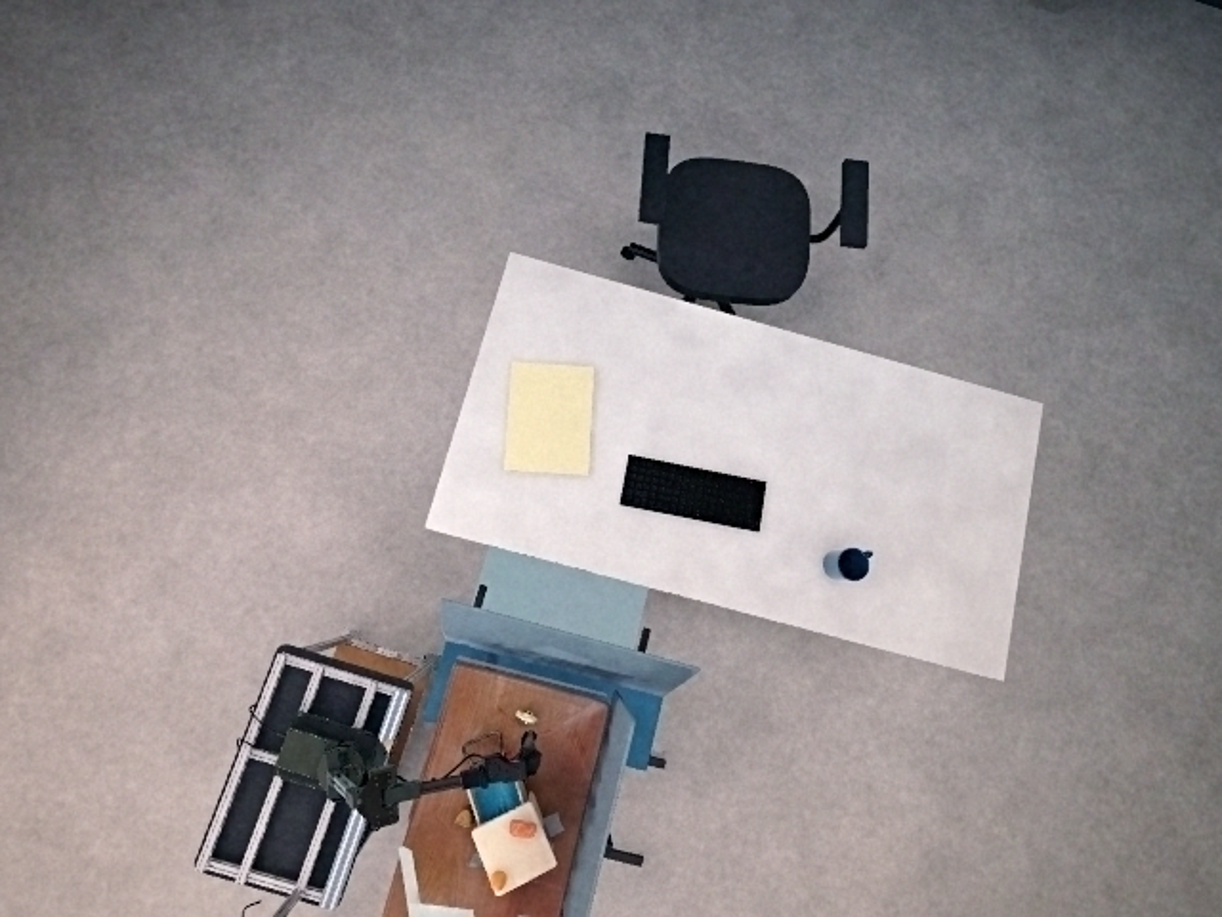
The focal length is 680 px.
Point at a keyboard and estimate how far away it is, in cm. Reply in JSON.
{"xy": [697, 488], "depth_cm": 171.6}
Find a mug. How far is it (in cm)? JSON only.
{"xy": [852, 566], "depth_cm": 172.7}
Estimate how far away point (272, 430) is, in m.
2.369
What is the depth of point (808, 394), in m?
1.805
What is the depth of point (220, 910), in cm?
211.1
